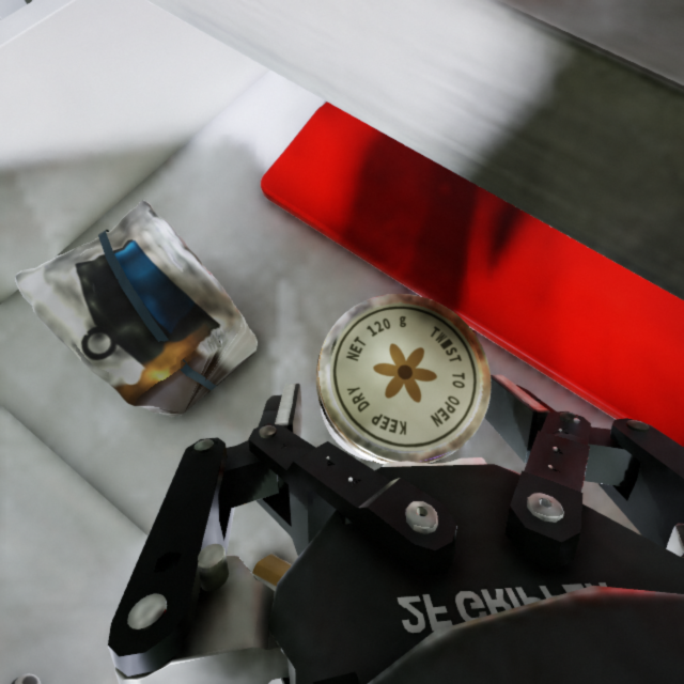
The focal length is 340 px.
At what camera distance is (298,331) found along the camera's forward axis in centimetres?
23.6

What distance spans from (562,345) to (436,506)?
208 mm

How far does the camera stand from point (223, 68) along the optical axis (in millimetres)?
274

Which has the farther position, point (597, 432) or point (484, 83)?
point (597, 432)

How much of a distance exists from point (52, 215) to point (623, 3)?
0.302 meters

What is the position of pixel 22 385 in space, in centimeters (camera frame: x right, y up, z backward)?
(-20.7, -2.8, -21.9)

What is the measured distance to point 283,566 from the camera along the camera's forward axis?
7.29 inches

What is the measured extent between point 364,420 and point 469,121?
3.94 inches

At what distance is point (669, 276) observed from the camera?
87 millimetres

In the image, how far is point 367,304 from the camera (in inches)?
5.69

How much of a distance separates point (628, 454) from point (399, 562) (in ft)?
0.291

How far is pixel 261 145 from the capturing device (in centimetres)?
28.6

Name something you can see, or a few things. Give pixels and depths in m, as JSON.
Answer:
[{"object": "packet", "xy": [127, 299], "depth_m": 0.175}]

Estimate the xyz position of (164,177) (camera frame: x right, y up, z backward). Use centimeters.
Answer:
(-14.4, 13.3, -27.3)

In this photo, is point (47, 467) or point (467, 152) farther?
point (47, 467)

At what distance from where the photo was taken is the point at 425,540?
2.46 inches

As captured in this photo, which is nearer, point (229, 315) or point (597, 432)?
point (597, 432)

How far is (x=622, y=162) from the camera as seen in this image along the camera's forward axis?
0.073 m
